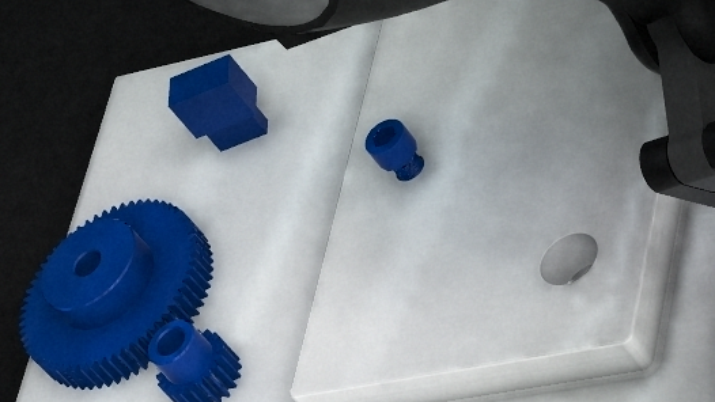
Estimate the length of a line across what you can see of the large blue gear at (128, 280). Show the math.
Real size ≈ 6.2 cm
Opposite edges: (40, 366), (191, 220)
Size in pixels = √((191 - 40)² + (366 - 220)²) = 210 px
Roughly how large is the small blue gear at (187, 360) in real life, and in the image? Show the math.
Real size ≈ 2.6 cm
Opposite edges: (159, 329), (221, 396)
Size in pixels = √((221 - 159)² + (396 - 329)²) = 91 px
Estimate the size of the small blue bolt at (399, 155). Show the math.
Real size ≈ 1.8 cm
Opposite edges: (375, 125), (416, 176)
Size in pixels = √((416 - 375)² + (176 - 125)²) = 65 px
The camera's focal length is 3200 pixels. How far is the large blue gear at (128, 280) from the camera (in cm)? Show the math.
Depth = focal length × real size / size in pixels = 3200 × 6.2 / 210 = 94.5 cm
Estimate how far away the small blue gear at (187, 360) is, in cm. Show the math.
Depth = focal length × real size / size in pixels = 3200 × 2.6 / 91 = 91.4 cm
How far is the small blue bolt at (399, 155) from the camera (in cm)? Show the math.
Depth = focal length × real size / size in pixels = 3200 × 1.8 / 65 = 88.6 cm
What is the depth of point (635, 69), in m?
0.874
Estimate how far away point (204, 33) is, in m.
1.022
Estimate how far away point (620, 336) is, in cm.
81.8
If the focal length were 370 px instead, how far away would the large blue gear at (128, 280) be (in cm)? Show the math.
Depth = focal length × real size / size in pixels = 370 × 6.2 / 210 = 10.9 cm
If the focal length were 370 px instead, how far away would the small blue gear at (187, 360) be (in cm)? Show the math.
Depth = focal length × real size / size in pixels = 370 × 2.6 / 91 = 10.6 cm
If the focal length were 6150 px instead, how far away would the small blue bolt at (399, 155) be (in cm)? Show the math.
Depth = focal length × real size / size in pixels = 6150 × 1.8 / 65 = 170.3 cm
